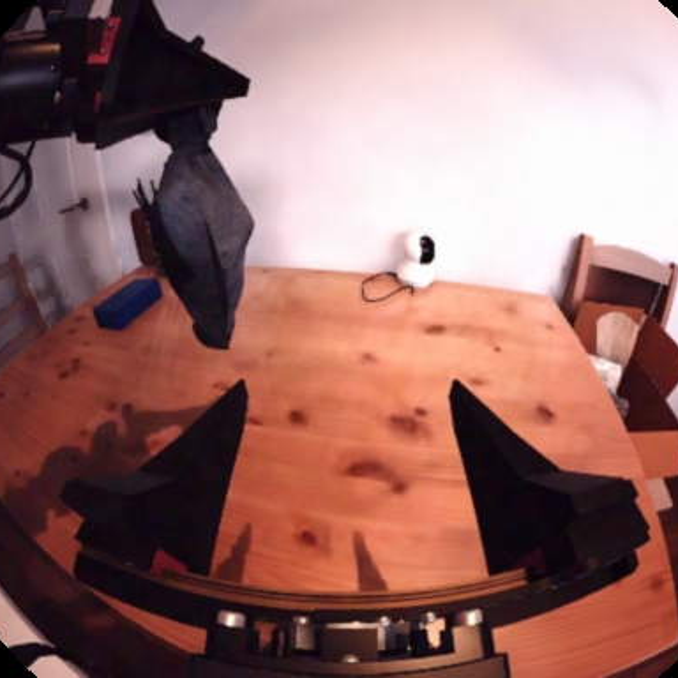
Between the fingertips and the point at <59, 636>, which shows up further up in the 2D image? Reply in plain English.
The fingertips are further up in the 2D image.
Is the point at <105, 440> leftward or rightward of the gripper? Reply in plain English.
left
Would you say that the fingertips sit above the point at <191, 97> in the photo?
Nope.
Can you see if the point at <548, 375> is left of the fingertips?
Nope
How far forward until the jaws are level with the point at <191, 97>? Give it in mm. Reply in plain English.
52 mm more.
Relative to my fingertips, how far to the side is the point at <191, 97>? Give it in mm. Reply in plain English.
Should be 71 mm left.
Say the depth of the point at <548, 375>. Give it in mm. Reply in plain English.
Depth: 426 mm.
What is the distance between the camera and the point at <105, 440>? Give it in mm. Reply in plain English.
312 mm from the camera.
